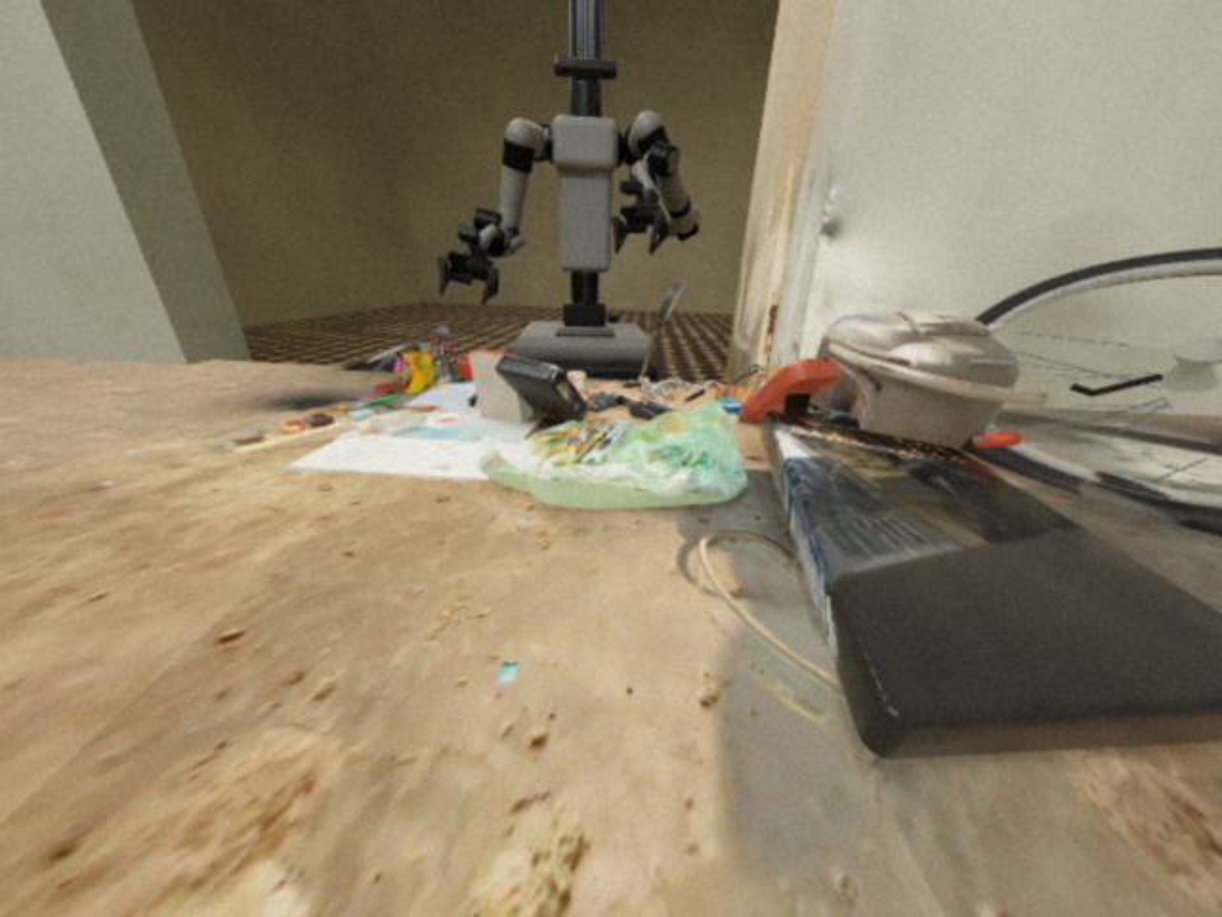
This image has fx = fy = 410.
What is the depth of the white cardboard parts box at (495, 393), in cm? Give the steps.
Actual span ≈ 14.7 cm
Opposite edges: (469, 353), (514, 421)
Span in pixels = √((514 - 469)² + (421 - 353)²) = 82 px
Depth = focal length × actual span / span in pixels = 410 × 14.7 / 82 = 73.5 cm
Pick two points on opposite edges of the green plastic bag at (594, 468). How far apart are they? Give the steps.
Actual span ≈ 36.6 cm
Opposite edges: (501, 483), (738, 447)
Span in pixels = √((738 - 501)² + (483 - 447)²) = 240 px
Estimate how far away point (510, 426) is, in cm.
75.1
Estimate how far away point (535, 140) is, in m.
1.163
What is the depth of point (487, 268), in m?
0.947
